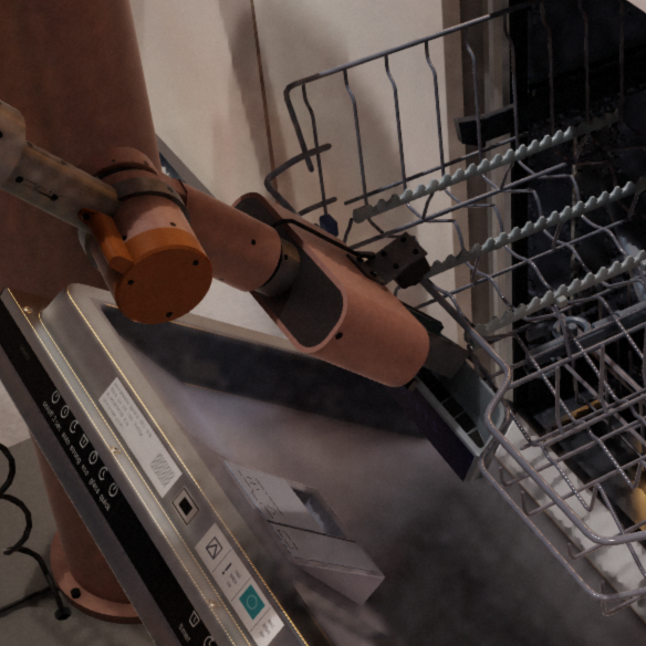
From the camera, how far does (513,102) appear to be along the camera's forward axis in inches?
53.09

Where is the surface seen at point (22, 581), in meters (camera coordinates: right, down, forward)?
(-0.319, 0.276, 1.766)

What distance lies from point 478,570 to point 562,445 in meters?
0.358

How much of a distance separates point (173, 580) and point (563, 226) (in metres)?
0.627

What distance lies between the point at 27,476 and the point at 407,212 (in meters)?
0.600

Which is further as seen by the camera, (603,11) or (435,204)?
(435,204)

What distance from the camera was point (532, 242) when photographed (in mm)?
1508

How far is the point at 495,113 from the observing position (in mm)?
1366

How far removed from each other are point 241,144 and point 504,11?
0.690 metres

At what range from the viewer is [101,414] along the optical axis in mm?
1166

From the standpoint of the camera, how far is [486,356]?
5.300 ft

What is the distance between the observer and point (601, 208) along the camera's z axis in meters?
1.524

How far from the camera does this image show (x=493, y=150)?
1438 mm

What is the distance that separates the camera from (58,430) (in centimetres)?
117.7

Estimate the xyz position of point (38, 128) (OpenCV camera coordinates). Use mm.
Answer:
(-230, -158, 1330)

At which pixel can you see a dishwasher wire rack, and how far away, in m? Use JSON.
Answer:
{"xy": [451, 420], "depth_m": 1.096}
